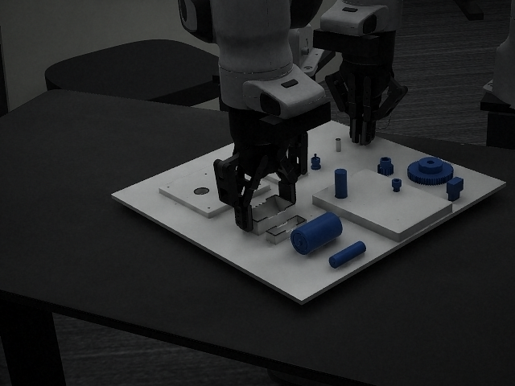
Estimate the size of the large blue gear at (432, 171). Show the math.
Actual span ≈ 6.3 cm
Endpoints: (407, 171), (453, 171)
Apparent span = 453 - 407 = 46 px
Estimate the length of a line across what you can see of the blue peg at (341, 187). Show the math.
Actual span ≈ 3.9 cm
Endpoints: (341, 168), (341, 198)
Apparent span = 198 - 168 = 30 px
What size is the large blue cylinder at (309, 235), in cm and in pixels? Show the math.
Actual span ≈ 6.7 cm
Endpoints: (292, 246), (340, 219)
Apparent span = √((340 - 292)² + (246 - 219)²) = 55 px
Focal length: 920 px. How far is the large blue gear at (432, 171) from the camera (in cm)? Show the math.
Depth = focal length × actual span / apparent span = 920 × 6.3 / 46 = 126.0 cm
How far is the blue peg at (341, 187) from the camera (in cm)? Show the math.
Depth = focal length × actual span / apparent span = 920 × 3.9 / 30 = 119.6 cm
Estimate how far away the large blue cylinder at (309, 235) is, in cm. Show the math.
Depth = focal length × actual span / apparent span = 920 × 6.7 / 55 = 112.1 cm
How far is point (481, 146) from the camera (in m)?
1.404
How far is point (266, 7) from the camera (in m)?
1.021
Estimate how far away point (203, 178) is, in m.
1.293
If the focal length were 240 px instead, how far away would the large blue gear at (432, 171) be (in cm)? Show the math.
Depth = focal length × actual span / apparent span = 240 × 6.3 / 46 = 32.9 cm
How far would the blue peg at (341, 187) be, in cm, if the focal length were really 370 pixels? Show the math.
Depth = focal length × actual span / apparent span = 370 × 3.9 / 30 = 48.1 cm
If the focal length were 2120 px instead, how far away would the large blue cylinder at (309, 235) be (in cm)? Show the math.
Depth = focal length × actual span / apparent span = 2120 × 6.7 / 55 = 258.3 cm
